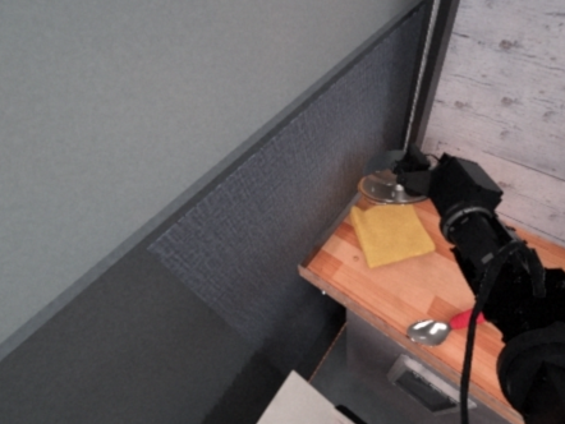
Q1. depth from camera for the yellow towel located at (372, 227)
A1. 49.1 cm

Q2. How far from the camera would you say the spoon located at (440, 332) is?
A2. 39.8 cm

Q3. Estimate how far the yellow towel located at (372, 227) lies from the spoon located at (440, 332) in the physical scene.
A3. 17.3 cm

Q4. Roughly how far is point (36, 363) from point (359, 156) in the actual scene?
A4. 40.9 cm

Q5. How far does point (243, 142) lie from the point of view of this shot?
A5. 27.3 cm

Q6. Please compare point (110, 54) and point (359, 156) and say which is nearer to the camera.
A6. point (110, 54)

